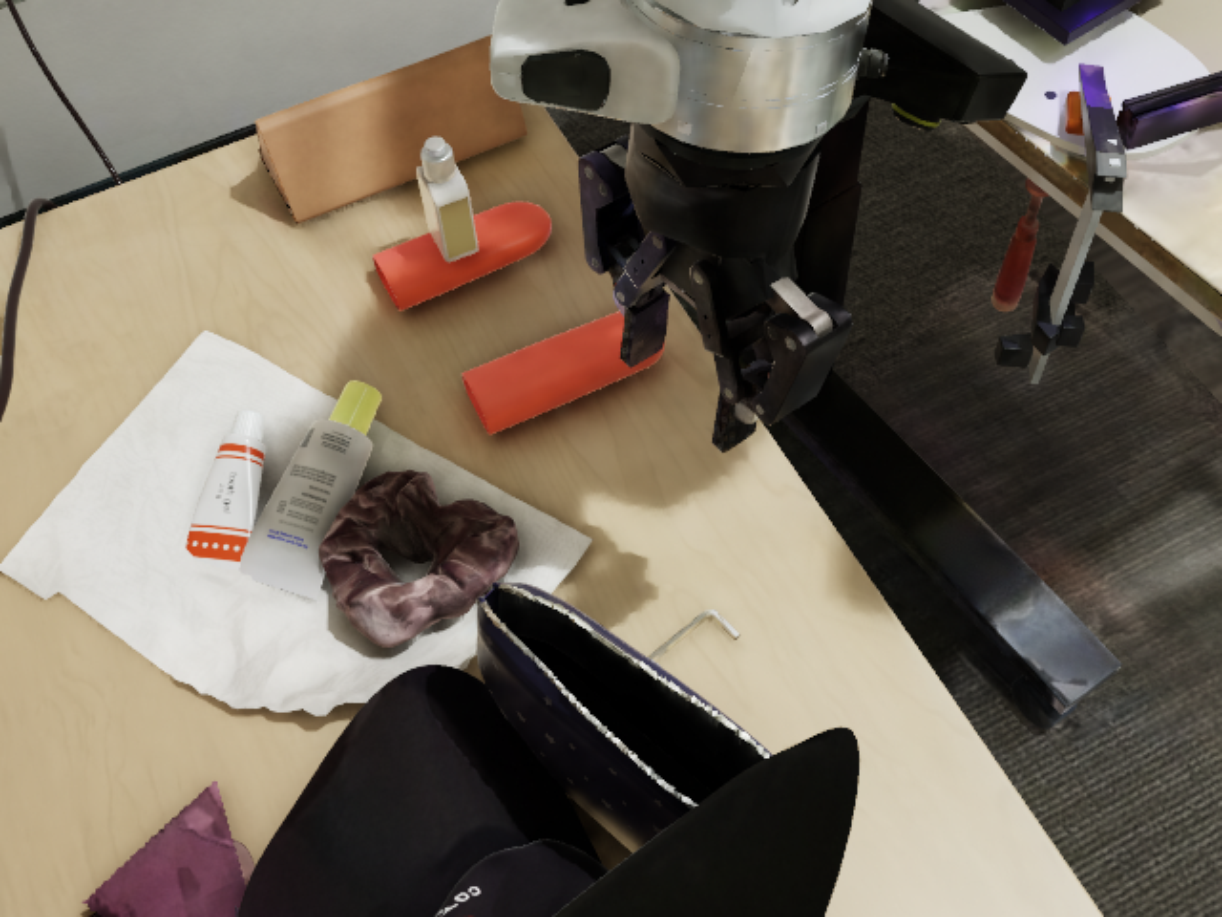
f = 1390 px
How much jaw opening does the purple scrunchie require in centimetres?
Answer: around 9.1cm
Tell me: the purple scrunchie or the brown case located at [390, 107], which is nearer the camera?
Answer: the purple scrunchie
